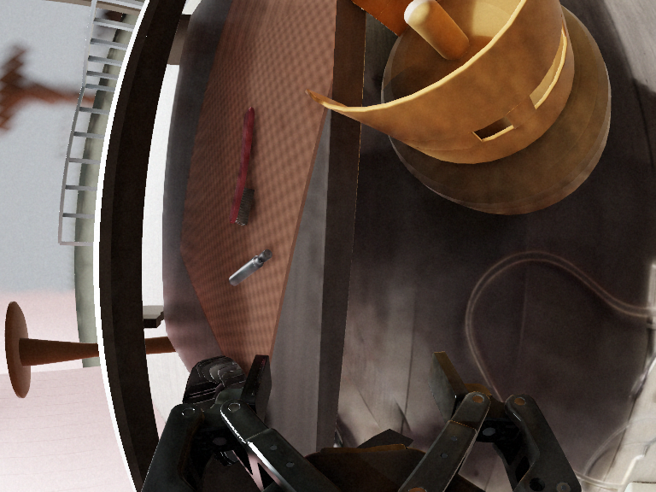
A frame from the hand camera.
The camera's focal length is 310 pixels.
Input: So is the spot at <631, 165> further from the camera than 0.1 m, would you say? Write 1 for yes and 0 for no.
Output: 1
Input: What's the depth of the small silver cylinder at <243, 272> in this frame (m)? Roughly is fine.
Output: Depth: 0.31 m.
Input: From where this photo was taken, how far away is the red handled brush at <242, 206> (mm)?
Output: I'd estimate 302 mm.
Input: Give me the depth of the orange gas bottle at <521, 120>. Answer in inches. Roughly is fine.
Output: The camera is 6 in from the orange gas bottle at <521, 120>.
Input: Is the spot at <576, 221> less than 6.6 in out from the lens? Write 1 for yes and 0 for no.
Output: 0
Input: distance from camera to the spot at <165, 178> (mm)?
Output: It's roughly 618 mm from the lens.
